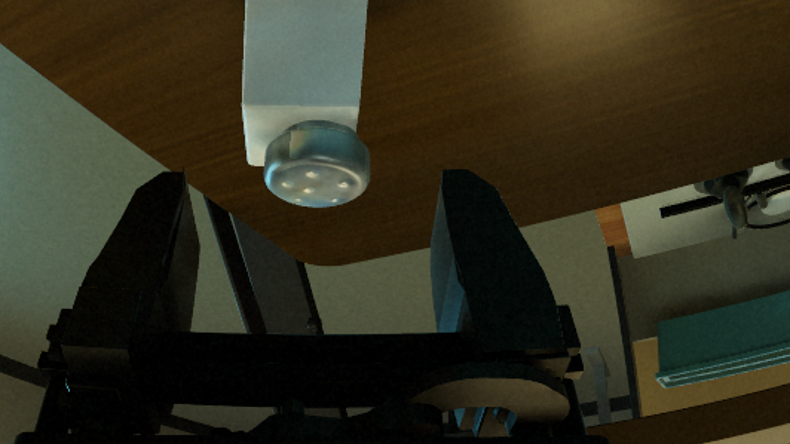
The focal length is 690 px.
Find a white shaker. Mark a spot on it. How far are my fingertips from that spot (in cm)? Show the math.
Where the fingertips would meet: at (315, 209), depth ≈ 15.2 cm
White shaker: at (294, 140), depth ≈ 16.0 cm
Ahead = object depth − fingertip depth = 16.0 − 15.2 = 0.8 cm
Right of the fingertips ≈ -0.5 cm
Down from the fingertips ≈ -1.5 cm
Total distance = √(ahead² + right² + down²) = √(0.8² + (-0.5)² + (-1.5)²) = 1.8 cm
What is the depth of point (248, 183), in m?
0.30
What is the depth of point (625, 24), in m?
0.21
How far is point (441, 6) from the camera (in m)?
0.21
